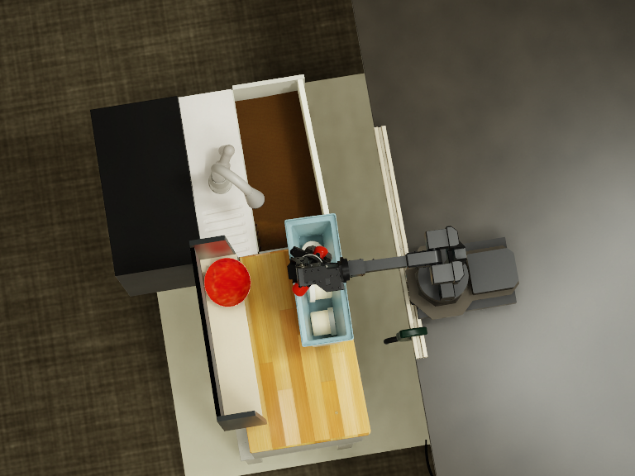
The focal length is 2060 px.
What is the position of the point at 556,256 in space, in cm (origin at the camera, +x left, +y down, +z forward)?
(-49.7, 3.9, 428.7)

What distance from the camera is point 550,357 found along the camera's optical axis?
13.963ft

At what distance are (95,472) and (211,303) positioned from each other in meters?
0.969

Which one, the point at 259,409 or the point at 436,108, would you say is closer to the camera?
the point at 259,409

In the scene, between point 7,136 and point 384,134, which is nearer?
point 384,134

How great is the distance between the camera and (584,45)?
4353mm

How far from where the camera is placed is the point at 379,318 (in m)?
4.954

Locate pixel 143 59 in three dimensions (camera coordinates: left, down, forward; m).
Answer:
(0.428, -0.440, 5.050)

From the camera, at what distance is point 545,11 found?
436.3 cm

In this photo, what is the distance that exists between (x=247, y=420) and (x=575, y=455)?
72.4 cm

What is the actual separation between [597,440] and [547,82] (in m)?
0.760

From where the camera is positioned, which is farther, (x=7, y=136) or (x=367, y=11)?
(x=7, y=136)

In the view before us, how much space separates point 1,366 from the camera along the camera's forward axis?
4939 millimetres

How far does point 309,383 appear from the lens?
165.59 inches

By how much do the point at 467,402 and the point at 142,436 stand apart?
1.002 meters

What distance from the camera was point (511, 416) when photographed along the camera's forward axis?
423.8 cm

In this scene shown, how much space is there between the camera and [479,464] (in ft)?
13.856
